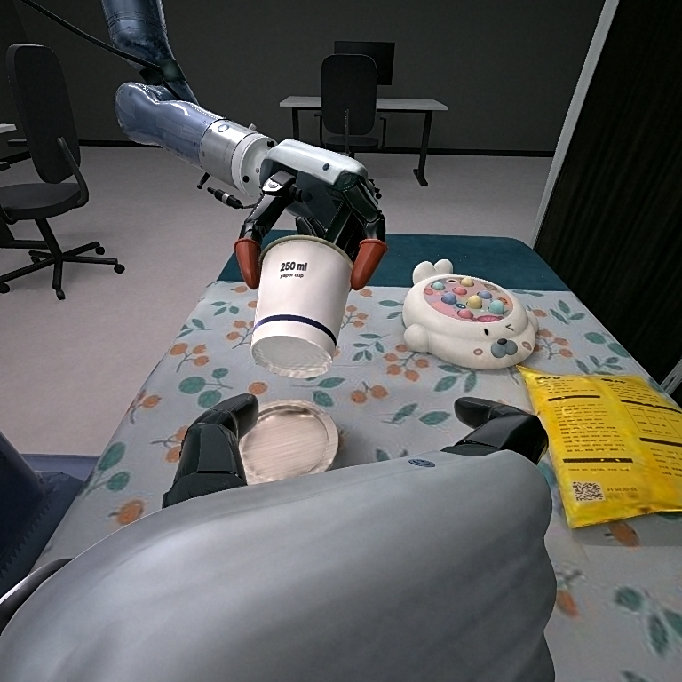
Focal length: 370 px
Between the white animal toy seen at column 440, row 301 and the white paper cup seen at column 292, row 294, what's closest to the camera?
The white paper cup is closest.
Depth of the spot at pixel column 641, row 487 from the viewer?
About 13.9 in from the camera.
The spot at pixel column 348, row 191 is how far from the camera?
10.9 in, roughly.
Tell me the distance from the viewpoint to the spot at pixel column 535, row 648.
It's about 3.1 in away.
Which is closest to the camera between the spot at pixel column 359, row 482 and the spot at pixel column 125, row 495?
The spot at pixel column 359, row 482, it seems.
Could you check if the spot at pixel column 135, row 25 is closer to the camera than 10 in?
Nope.
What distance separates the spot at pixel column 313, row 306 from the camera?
I'd say 9.0 in.
